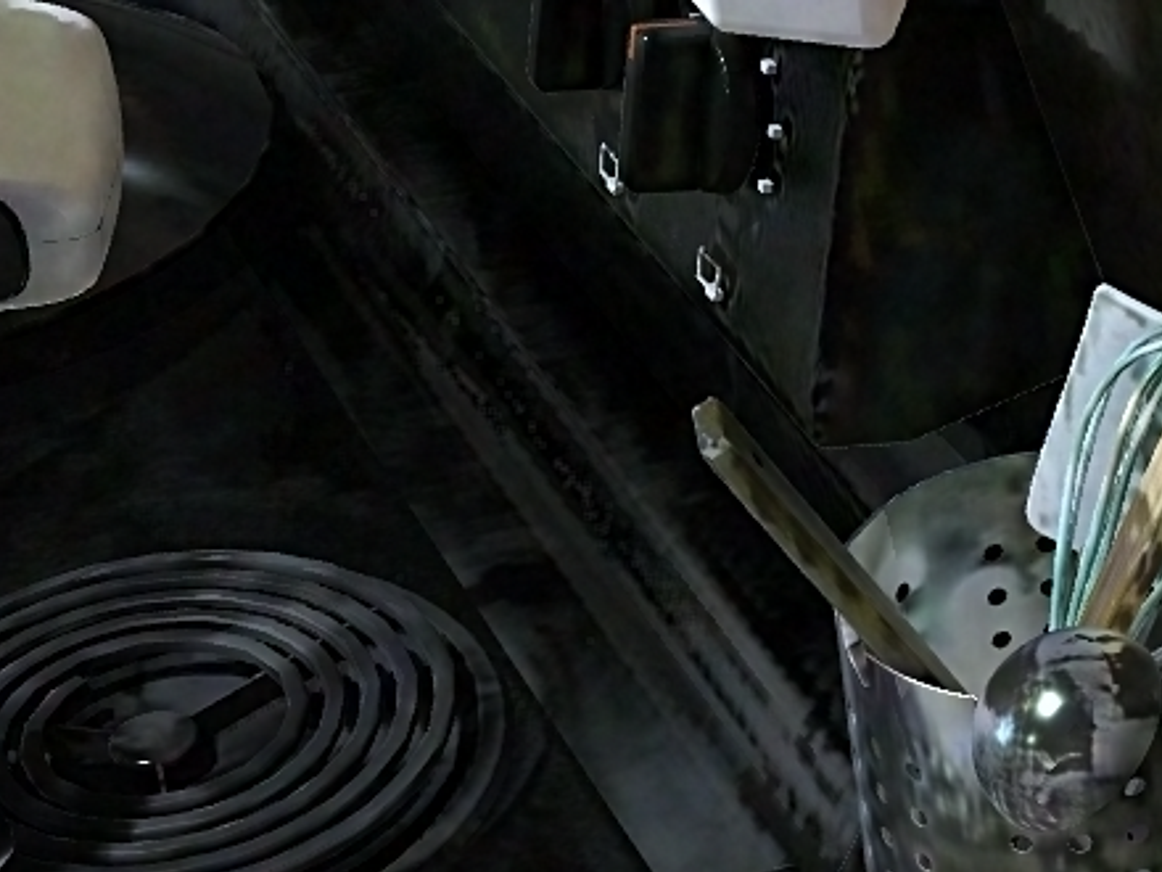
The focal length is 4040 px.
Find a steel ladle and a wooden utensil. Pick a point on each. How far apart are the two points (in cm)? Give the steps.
Steel ladle: pixel (1102, 701), depth ≈ 98.9 cm
Wooden utensil: pixel (788, 511), depth ≈ 103.4 cm
Difference in the image plane ≈ 8.9 cm
Depth difference = 103.4 − 98.9 = 4.5 cm
Distance = √(difference in the image plane² + depth difference²) = √(8.9² + 4.5²) = 10.0 cm
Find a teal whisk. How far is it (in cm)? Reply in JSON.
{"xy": [1115, 490], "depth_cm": 111.2}
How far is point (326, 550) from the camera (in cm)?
141.0
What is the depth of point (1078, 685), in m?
0.991
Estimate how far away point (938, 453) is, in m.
1.213
